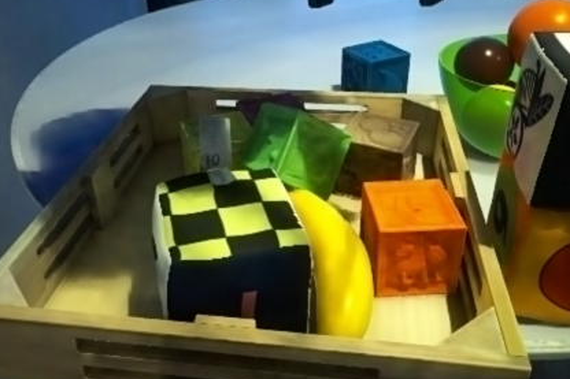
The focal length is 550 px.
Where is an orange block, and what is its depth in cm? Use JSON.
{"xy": [413, 251], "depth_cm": 33.8}
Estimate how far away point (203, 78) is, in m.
0.693
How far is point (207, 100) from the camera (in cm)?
53.4
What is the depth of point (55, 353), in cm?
28.8
